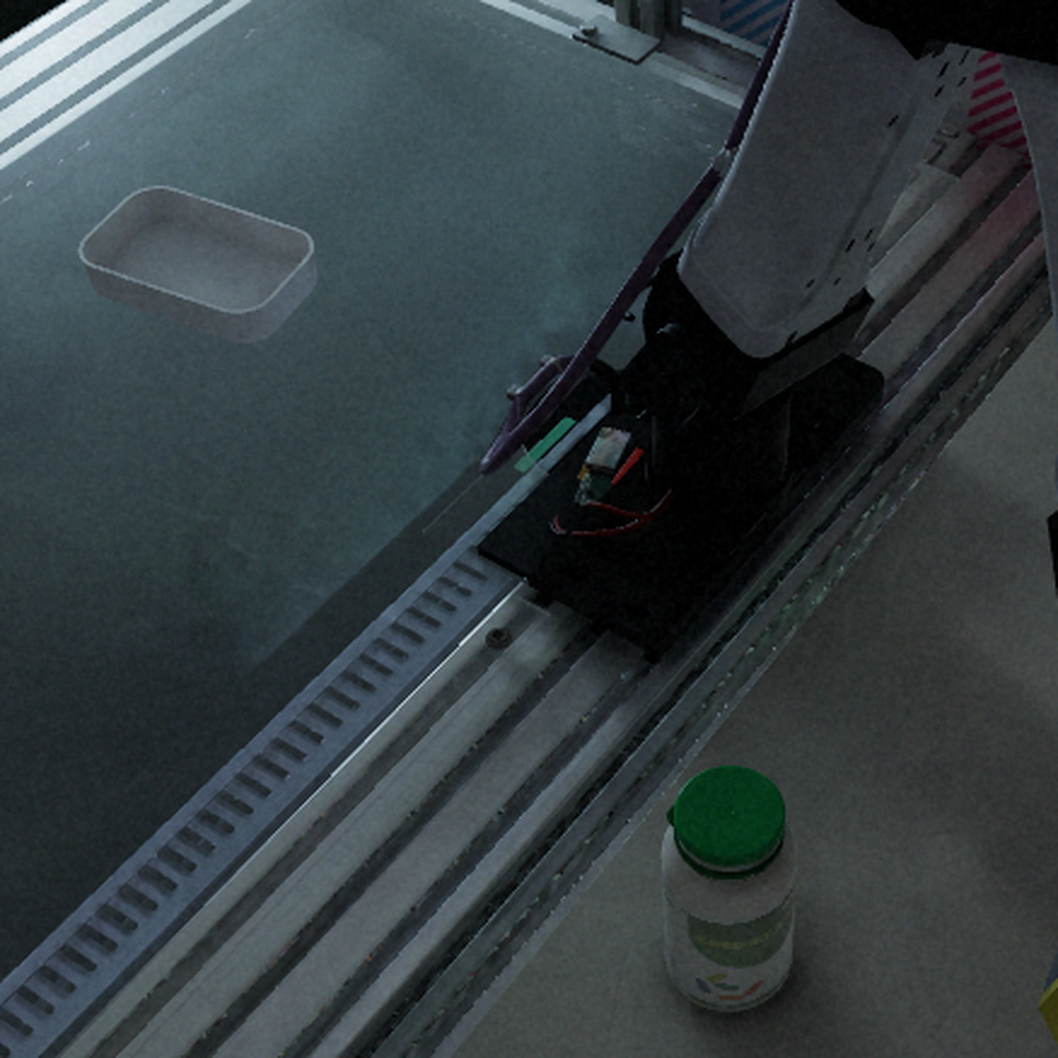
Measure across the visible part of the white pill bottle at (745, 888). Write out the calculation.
Real span ~ 4.8 cm
Endpoints: (661, 888), (794, 888)
Span in the image = 794 - 661 = 133 px
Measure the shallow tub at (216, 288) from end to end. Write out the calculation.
Real span ~ 11.6 cm
Endpoints: (94, 228), (303, 297)
Span in the image = sqrt((303 - 94)**2 + (297 - 228)**2) = 220 px
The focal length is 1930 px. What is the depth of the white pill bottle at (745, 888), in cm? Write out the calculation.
Depth = focal length * real span / span in the image = 1930 * 4.8 / 133 = 69.7 cm
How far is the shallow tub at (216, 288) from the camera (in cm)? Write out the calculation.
Depth = focal length * real span / span in the image = 1930 * 11.6 / 220 = 101.8 cm
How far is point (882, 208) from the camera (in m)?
0.710
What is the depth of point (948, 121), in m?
1.114
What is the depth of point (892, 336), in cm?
99.9
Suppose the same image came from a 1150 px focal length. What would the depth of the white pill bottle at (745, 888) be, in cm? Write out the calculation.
Depth = focal length * real span / span in the image = 1150 * 4.8 / 133 = 41.5 cm
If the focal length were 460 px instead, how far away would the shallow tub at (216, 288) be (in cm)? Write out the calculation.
Depth = focal length * real span / span in the image = 460 * 11.6 / 220 = 24.3 cm
